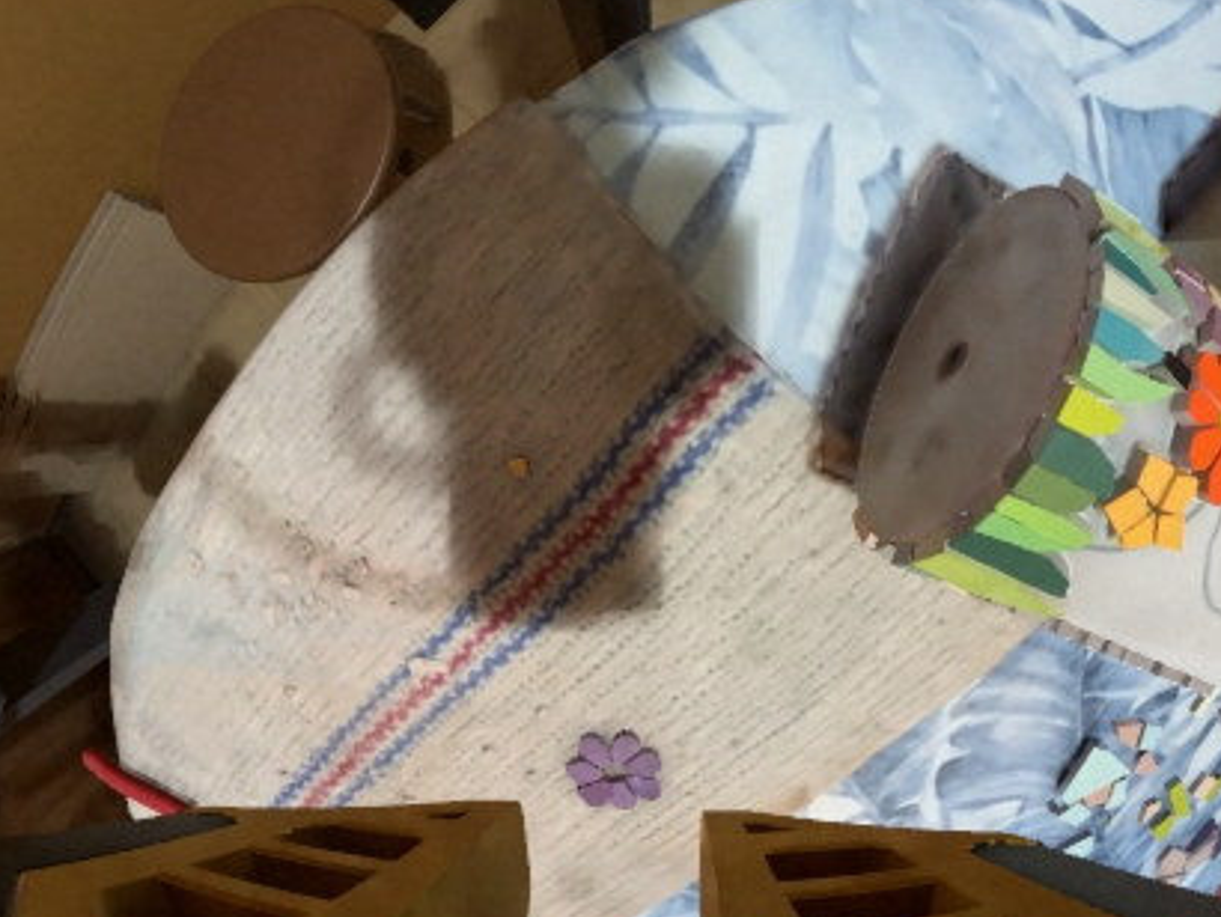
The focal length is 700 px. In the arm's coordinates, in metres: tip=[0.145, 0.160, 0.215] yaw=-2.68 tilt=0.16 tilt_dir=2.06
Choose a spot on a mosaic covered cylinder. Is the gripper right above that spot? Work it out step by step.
Mosaic covered cylinder: pixel (1124, 480)
Going straight down, the gripper lands at: (641, 501)
Offset right in the image ≈ 0.099 m
Offset up in the image ≈ 0.031 m
Image right, in the arm's axes = (cos(yaw), sin(yaw)) = (cos(-2.68), sin(-2.68)) = (-0.895, -0.445)
Image up, in the arm's axes = (-sin(yaw), cos(yaw)) = (0.445, -0.895)
Move = offset right × image right + offset up × image up = 0.099 × (-0.895, -0.445) + 0.031 × (0.445, -0.895) = (-0.075, -0.072) m
Goal = tip + move = (0.145, 0.160) + (-0.075, -0.072) = (0.070, 0.088) m
Length of the move = √((-0.075)² + (-0.072)²) = 0.104 m
Lined up (within 0.02 m)? 0.104 ≥ 0.02, so no
